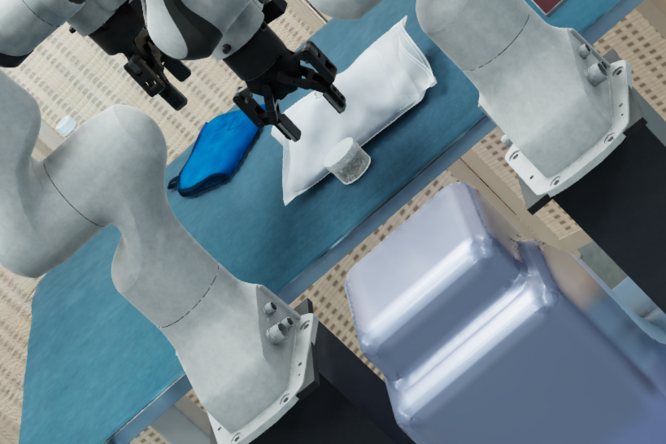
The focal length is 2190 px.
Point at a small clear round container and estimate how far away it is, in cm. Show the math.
Position in the image: (359, 163)
Edge pixels: (341, 181), (367, 153)
Size in pixels = √((367 − 341)² + (181 − 153)²) = 38 px
True size ≈ 5.1 cm
Depth = focal length × true size ÷ size in pixels = 2190 × 5.1 ÷ 38 = 293.9 cm
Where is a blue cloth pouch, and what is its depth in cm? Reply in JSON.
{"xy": [225, 145], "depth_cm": 338.7}
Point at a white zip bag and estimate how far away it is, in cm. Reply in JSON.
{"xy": [404, 76], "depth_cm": 298.3}
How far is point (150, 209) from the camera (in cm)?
262.2
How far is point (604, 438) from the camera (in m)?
2.558
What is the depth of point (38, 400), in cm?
325.1
